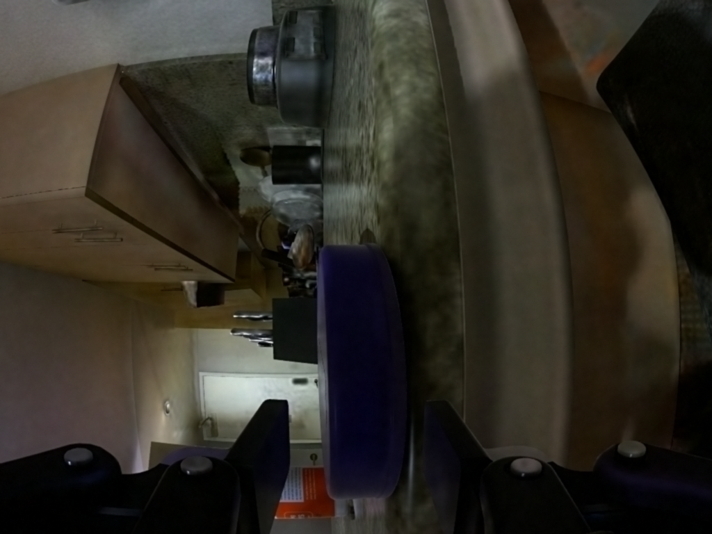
Q: please estimate depth for the spot at pixel x=513, y=462
Options: 0.04 metres | 0.02 metres
A: 0.04 metres
Q: Find the depth of the spot at pixel x=506, y=263.
Options: 0.06 metres | 0.15 metres | 0.09 metres
A: 0.15 metres
Q: Find the distance between the spot at pixel x=522, y=234 and the camera.
Options: 0.15 metres | 0.08 metres
A: 0.15 metres
Q: From the camera's point of view, is the spot at pixel x=271, y=507 or the spot at pixel x=442, y=205 farther away?
Options: the spot at pixel x=442, y=205 | the spot at pixel x=271, y=507
A: the spot at pixel x=442, y=205
